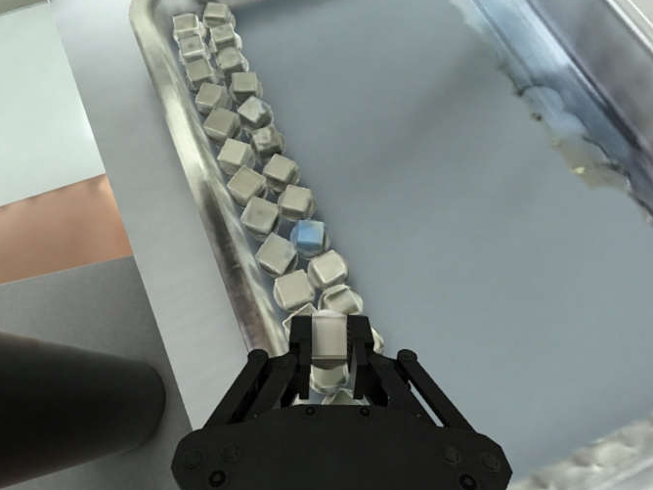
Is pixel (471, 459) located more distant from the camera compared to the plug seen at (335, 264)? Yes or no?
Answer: no
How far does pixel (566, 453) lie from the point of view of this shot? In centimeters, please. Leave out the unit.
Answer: 22.7
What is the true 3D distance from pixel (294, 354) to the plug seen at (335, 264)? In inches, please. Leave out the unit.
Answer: 4.0
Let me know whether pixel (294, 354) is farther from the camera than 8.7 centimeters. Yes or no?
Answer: yes
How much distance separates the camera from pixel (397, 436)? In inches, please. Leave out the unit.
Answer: 4.4
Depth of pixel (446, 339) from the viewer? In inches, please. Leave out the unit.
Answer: 10.1
